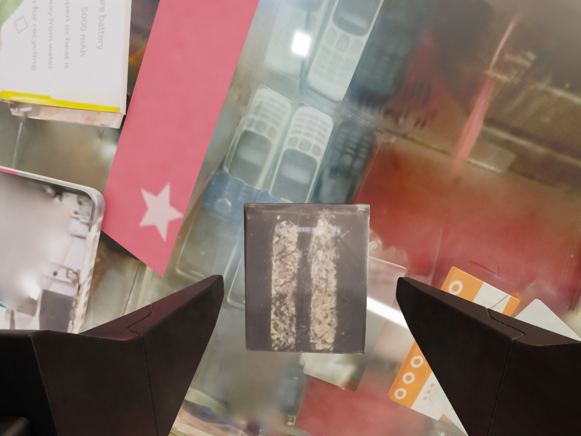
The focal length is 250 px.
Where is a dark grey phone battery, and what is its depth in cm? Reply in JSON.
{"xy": [302, 268], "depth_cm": 12.0}
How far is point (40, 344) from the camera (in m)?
0.04
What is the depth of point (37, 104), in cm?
11.9
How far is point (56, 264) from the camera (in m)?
0.12
